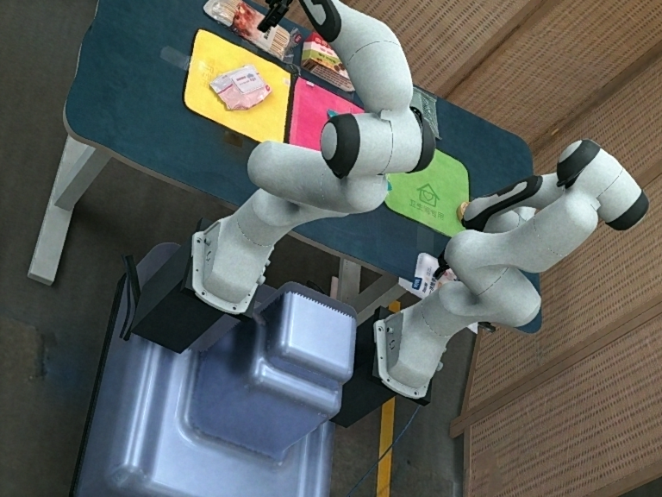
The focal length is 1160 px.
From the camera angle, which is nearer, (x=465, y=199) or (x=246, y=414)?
(x=246, y=414)

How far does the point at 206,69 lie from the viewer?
2.922m

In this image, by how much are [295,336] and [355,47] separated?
2.549 feet

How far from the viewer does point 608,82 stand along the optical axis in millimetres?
3926

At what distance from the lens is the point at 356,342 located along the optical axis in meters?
2.894

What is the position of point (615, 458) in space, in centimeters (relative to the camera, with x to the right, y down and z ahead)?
(76.0, 56.1, 309.1)

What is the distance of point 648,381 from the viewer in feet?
10.166

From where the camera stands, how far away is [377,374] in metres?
2.716

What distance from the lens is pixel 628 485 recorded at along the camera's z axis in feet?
9.837

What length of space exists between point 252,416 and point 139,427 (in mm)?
265

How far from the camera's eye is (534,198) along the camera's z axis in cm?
262.7

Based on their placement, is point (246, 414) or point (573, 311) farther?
point (573, 311)

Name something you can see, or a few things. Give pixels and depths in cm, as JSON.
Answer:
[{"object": "yellow mat", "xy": [200, 73], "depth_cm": 290.2}]

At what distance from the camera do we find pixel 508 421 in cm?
357.4

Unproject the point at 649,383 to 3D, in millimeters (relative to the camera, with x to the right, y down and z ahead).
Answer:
(852, 361, 3093)

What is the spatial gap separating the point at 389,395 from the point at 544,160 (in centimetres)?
155.8

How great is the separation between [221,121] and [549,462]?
137.4 centimetres

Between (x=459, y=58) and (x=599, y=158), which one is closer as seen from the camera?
(x=599, y=158)
